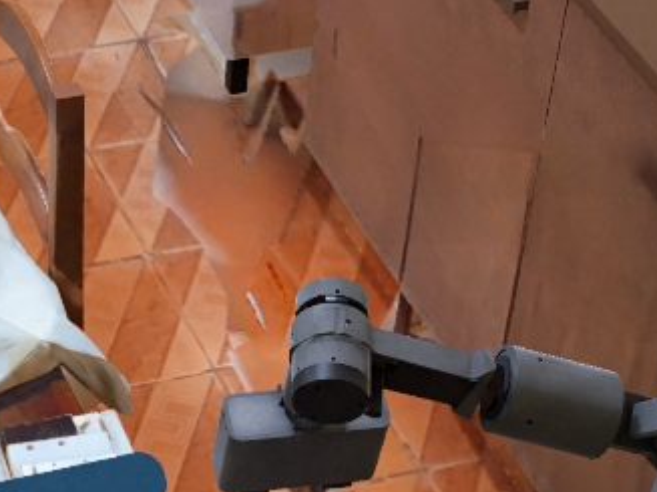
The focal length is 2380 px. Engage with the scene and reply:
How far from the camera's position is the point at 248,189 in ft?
13.76

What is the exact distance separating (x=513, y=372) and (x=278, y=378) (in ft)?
6.39

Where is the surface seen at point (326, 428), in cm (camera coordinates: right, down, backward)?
(-0.2, 15.1, -195.9)

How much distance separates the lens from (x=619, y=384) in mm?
1880

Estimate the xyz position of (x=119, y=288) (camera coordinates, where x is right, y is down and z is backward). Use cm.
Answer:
(-34.7, 7.0, -394.1)

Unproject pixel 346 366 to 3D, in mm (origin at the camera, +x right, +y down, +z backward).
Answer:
(14, 91, -1789)

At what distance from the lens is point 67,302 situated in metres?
2.72

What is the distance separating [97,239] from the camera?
4041 mm

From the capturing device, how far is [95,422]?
8.034 ft

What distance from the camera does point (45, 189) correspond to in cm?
276.0

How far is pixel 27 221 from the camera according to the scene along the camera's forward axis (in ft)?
13.34

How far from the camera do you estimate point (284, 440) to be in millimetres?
1952

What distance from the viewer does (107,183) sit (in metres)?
4.17
